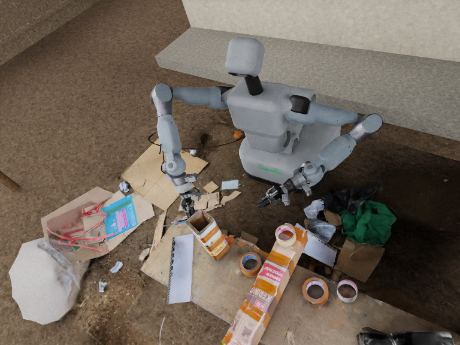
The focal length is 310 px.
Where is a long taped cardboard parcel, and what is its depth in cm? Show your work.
Position in the image: (288, 256)
Edge pixels: (254, 282), (280, 296)
Apparent size = √((280 - 254)² + (296 - 282)²) = 30 px
True size ≈ 13.1 cm
Distance from the camera = focal length × true size / apparent size = 310 × 13.1 / 30 = 135.4 cm
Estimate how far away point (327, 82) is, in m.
2.469
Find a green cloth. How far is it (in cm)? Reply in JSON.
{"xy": [367, 226], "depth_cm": 172.0}
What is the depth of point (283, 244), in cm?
137.1
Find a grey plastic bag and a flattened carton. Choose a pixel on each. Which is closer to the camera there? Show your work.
Grey plastic bag: at (314, 226), depth ≈ 175.3 cm
Flattened carton: at (137, 213), depth ≈ 225.2 cm
Compare the depths: 175.3 < 225.2
Closer to the camera: grey plastic bag
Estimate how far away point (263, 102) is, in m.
1.455
